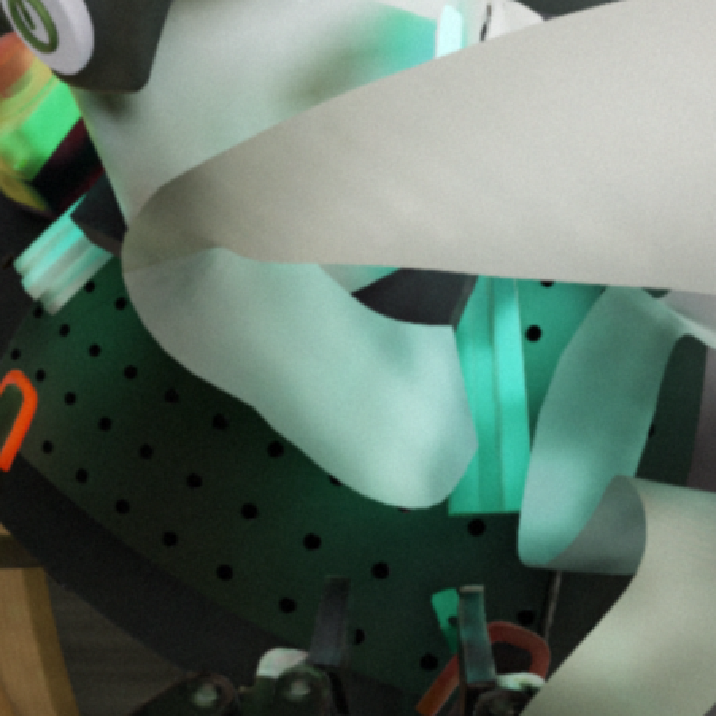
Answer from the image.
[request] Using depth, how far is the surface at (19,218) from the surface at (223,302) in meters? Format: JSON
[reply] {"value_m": 0.288}
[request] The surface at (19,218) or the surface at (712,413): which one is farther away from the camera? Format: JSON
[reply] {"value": "surface at (19,218)"}
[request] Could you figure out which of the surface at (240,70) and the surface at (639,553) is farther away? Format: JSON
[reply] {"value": "surface at (639,553)"}
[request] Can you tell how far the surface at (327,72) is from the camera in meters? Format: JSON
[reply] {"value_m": 0.093}
